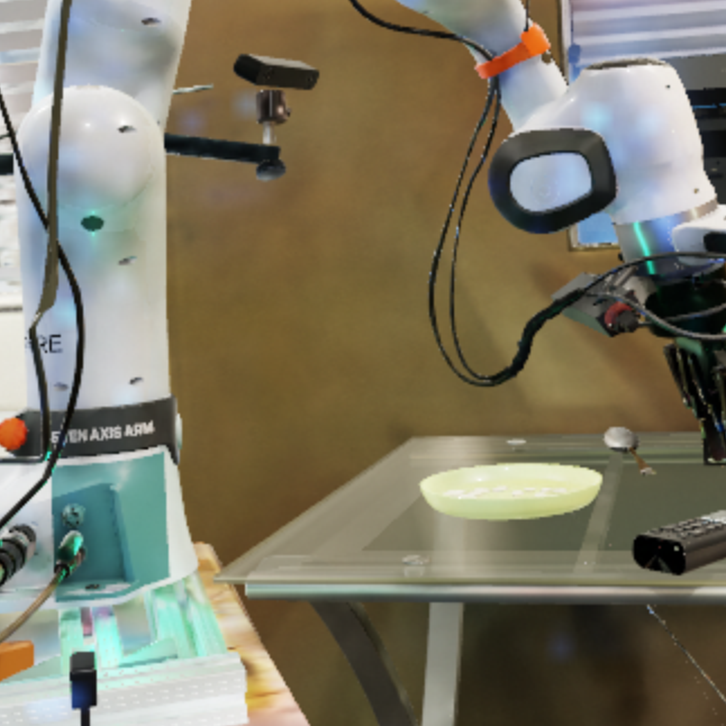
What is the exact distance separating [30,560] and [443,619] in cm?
75.2

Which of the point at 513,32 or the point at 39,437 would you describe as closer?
the point at 39,437

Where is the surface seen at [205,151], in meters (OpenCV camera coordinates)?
(-0.191, -0.259, 1.471)

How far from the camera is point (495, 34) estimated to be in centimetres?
106.6

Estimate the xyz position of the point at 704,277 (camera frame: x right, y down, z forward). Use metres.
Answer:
(0.280, -0.070, 0.977)

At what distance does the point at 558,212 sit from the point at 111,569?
44.6 cm

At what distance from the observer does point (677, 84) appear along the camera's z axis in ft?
3.132

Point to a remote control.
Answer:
(718, 531)

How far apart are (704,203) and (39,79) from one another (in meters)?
0.558

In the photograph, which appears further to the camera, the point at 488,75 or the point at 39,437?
the point at 488,75

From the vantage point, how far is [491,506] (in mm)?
1166

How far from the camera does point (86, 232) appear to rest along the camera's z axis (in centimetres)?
90.7

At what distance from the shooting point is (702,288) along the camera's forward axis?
3.203 ft

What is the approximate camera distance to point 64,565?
904 millimetres

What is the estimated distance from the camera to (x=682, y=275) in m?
0.981

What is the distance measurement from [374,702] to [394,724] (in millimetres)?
55

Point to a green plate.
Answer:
[527,475]

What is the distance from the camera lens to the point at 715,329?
0.983 meters
